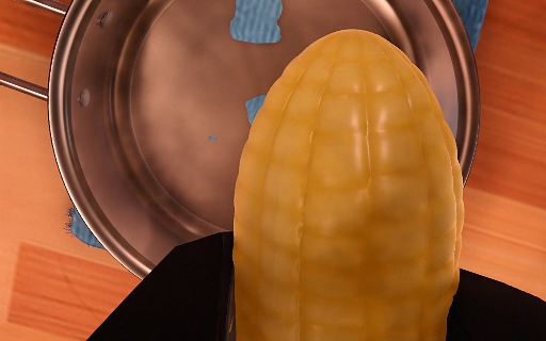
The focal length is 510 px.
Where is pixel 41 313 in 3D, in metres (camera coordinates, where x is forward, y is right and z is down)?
(0.170, -0.078, 0.048)

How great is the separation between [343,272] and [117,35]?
0.333 ft

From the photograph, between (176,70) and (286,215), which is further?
(176,70)

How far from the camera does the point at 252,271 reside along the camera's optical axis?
66 millimetres

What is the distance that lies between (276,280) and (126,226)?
0.080 m

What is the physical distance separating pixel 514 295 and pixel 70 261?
5.42 inches

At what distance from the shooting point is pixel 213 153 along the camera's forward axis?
0.481 feet

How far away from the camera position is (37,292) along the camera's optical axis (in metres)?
0.168

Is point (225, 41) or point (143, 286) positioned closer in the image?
point (143, 286)

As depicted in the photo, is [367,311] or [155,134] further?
[155,134]

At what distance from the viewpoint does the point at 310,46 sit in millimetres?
64

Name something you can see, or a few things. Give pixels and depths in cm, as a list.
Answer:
- yellow corn cob (382, 216): 5.6 cm

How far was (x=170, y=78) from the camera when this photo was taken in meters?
0.140

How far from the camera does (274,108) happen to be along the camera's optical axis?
0.203 ft

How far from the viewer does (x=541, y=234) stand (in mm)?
160

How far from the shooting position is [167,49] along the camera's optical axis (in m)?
0.138

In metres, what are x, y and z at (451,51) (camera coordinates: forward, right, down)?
(0.112, 0.039, -0.026)

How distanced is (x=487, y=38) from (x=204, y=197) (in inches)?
3.65
